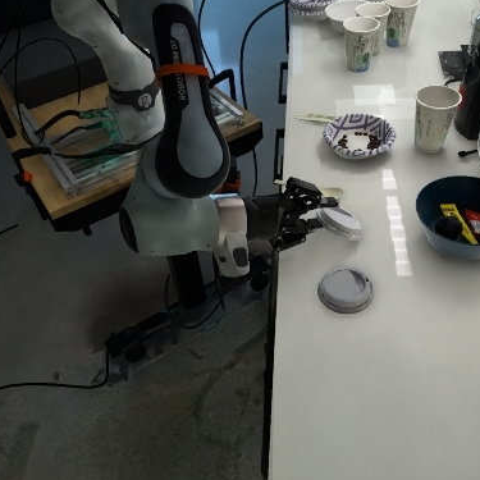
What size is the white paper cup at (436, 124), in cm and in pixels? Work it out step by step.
True size: about 13.5 cm
Edge pixels: (436, 152), (438, 84)
Apparent size = sqrt((438 - 436)^2 + (152 - 84)^2) = 68 px
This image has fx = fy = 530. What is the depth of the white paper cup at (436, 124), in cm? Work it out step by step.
Distance = focal length * true size / apparent size = 530 * 13.5 / 68 = 105.2 cm
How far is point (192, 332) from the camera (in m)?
1.915
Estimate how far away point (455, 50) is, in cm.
141.8
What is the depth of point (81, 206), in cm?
129.8
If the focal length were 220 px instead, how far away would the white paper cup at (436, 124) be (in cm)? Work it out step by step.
Distance = focal length * true size / apparent size = 220 * 13.5 / 68 = 43.7 cm
